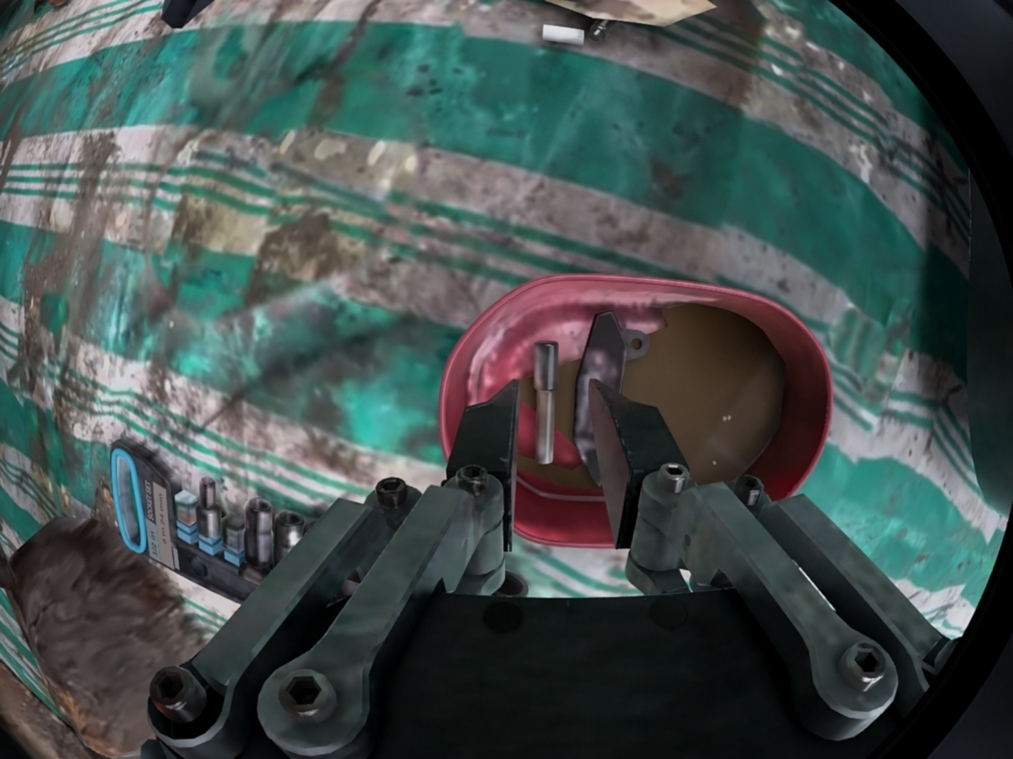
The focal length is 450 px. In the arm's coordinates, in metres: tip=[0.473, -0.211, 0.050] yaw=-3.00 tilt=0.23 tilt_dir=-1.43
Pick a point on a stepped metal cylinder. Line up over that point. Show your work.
Stepped metal cylinder: at (544, 449)
Going straight down, the gripper lands at: (545, 356)
Gap right in the image ≈ 0.000 m
Gap up in the image ≈ -0.048 m
Image right, in the arm's axes = (cos(yaw), sin(yaw)) = (cos(-3.00), sin(-3.00)) = (-0.990, -0.141)
Image up, in the arm's axes = (-sin(yaw), cos(yaw)) = (0.141, -0.990)
Move = gap right · image right + gap up · image up = 0.000 · (-0.990, -0.141) + (-0.048) · (0.141, -0.990) = (-0.007, 0.048) m
Target = tip + move = (0.473, -0.211) + (-0.007, 0.048) = (0.466, -0.163) m
Length of the move = √((-0.007)² + 0.048²) = 0.049 m
Already lined up (within 0.02 m)? 0.049 ≥ 0.02, so no
